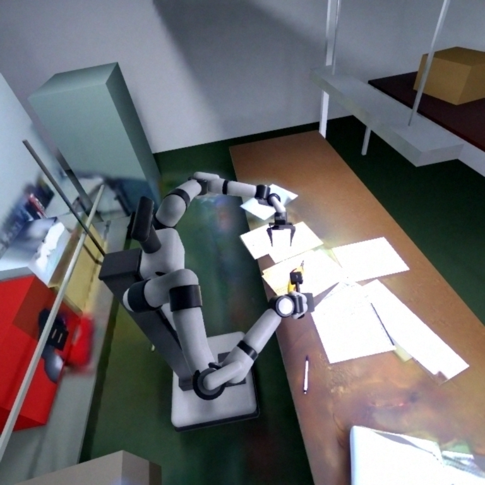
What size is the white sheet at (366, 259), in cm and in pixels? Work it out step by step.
True size ≈ 27.2 cm
Opposite edges: (341, 265), (396, 253)
Size in the image = √((396 − 341)² + (265 − 253)²) = 56 px
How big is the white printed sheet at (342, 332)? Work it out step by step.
True size ≈ 24.8 cm
Opposite edges: (320, 338), (383, 324)
Size in the image = √((383 − 320)² + (338 − 324)²) = 65 px
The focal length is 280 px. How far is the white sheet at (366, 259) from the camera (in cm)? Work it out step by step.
Distance = focal length × true size / size in the image = 280 × 27.2 / 56 = 136.0 cm
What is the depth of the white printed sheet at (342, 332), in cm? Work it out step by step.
Distance = focal length × true size / size in the image = 280 × 24.8 / 65 = 106.8 cm
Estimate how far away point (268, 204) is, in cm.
119.3
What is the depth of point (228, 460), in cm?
150.7
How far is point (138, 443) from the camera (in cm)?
161.4
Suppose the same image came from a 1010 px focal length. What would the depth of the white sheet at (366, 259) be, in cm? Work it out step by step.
Distance = focal length × true size / size in the image = 1010 × 27.2 / 56 = 490.6 cm
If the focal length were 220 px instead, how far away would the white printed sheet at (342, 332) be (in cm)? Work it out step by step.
Distance = focal length × true size / size in the image = 220 × 24.8 / 65 = 83.9 cm
